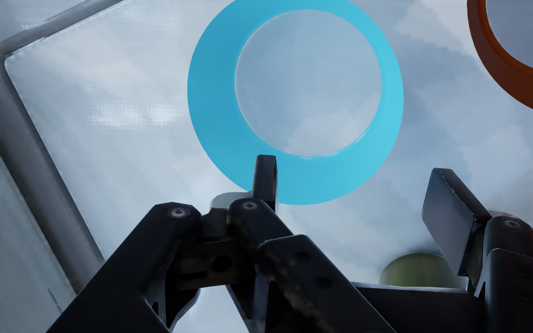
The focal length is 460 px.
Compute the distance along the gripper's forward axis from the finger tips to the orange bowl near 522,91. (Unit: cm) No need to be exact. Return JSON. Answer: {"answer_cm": 6}
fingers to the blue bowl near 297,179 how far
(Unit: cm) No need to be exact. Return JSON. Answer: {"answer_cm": 11}
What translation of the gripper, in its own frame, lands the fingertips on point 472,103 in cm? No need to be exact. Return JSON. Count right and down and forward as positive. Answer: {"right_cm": 9, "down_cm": 0, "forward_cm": 10}
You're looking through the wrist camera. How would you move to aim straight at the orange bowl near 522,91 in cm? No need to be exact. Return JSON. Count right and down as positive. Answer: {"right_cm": 9, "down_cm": -2}
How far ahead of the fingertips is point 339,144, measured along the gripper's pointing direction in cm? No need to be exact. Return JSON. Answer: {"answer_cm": 11}
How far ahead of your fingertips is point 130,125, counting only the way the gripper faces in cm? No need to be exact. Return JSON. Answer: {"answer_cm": 16}
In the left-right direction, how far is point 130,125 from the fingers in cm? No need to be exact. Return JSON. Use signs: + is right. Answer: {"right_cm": -13}
